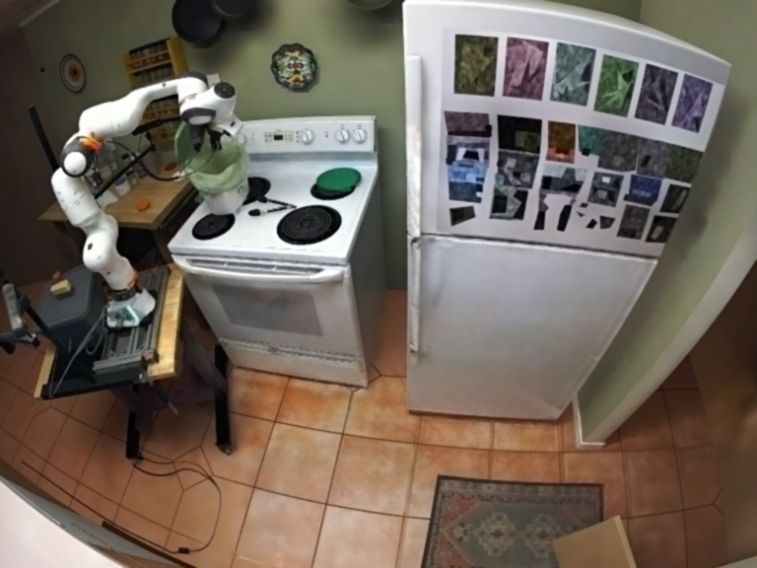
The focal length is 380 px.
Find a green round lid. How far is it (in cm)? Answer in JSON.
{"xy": [345, 181], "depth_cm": 155.5}
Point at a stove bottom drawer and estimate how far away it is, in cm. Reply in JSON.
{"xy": [243, 351], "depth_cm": 183.8}
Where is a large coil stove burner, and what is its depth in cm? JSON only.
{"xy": [301, 230], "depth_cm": 135.6}
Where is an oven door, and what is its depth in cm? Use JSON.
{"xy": [255, 302], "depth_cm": 151.4}
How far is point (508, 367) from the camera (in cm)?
134.0
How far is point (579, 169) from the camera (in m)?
0.756
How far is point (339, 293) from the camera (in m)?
1.379
